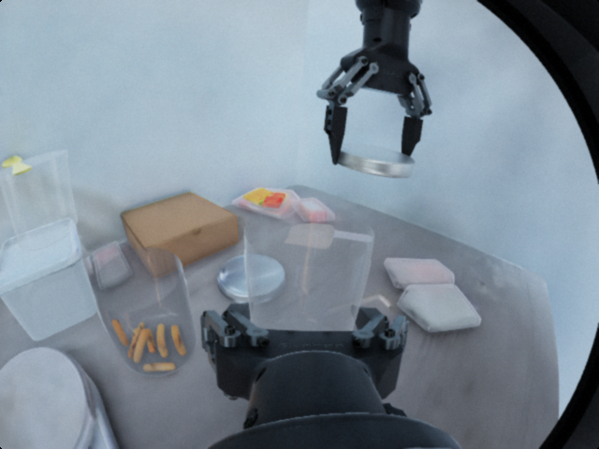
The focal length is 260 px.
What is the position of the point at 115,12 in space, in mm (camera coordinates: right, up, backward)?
(-297, 342, -235)

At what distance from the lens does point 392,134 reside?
52.6cm

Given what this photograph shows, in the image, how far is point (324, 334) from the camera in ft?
0.43

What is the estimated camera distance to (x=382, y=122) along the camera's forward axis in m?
0.53

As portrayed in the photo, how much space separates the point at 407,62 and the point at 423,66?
0.30 metres

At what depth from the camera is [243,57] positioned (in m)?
0.47

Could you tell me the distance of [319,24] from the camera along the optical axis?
52.8 centimetres

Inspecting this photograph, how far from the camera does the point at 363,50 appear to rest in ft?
0.65

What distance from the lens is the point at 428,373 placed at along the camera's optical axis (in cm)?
21.8

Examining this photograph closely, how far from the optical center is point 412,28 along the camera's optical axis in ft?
1.31

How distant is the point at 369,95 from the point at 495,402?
1.990ft

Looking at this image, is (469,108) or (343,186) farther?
(343,186)

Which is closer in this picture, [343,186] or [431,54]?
[431,54]

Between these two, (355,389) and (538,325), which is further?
(538,325)

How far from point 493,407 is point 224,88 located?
666mm

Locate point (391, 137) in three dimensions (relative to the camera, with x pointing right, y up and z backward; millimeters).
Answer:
(207, 197, -530)

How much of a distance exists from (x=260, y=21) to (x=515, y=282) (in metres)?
0.76
